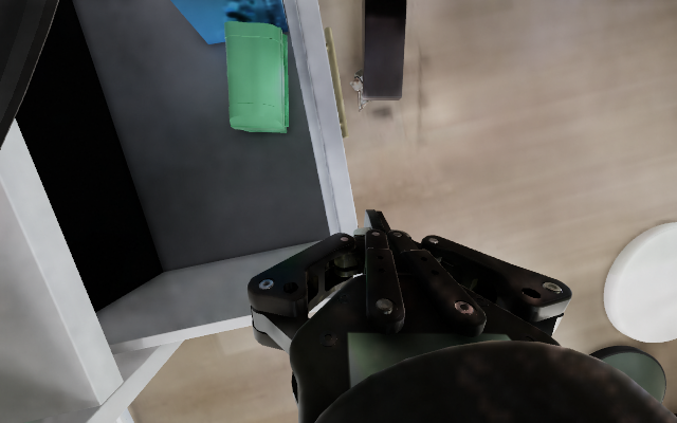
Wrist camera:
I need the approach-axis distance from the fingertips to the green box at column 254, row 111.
0.183 m.
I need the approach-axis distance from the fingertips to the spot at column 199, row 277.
0.141 m.
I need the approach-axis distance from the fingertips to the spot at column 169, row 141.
0.260 m.
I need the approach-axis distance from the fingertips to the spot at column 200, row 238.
0.221 m.
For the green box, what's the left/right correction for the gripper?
0.142 m left.
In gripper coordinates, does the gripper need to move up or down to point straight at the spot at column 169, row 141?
Up.
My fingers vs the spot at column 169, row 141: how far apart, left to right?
0.325 m left.
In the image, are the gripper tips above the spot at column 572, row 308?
Yes.
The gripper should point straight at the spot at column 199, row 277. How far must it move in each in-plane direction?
0.252 m left and 0.165 m down.
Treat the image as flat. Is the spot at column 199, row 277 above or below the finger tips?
Below.
